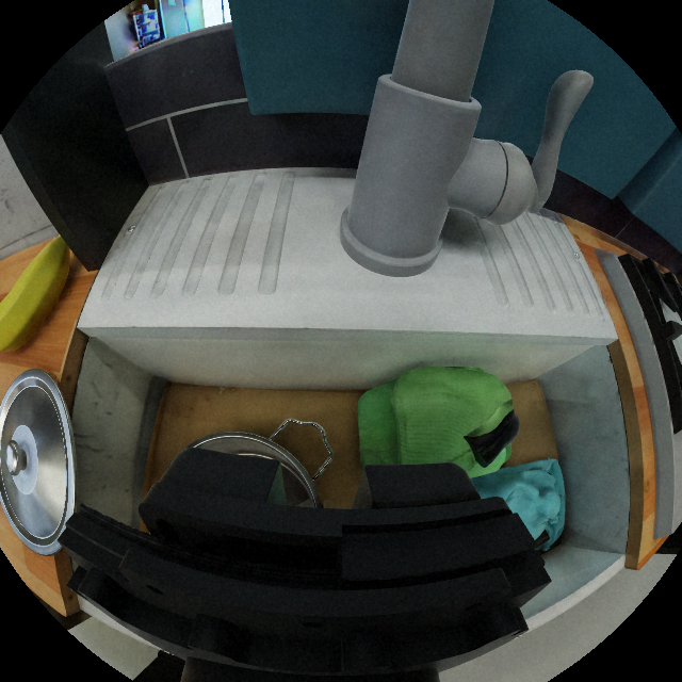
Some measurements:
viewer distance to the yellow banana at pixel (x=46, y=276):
8.6 centimetres
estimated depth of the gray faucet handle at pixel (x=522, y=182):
7.2 centimetres
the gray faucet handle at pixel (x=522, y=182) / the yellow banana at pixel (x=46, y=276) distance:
23.0 centimetres
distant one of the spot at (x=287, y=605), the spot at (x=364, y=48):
the spot at (x=364, y=48)
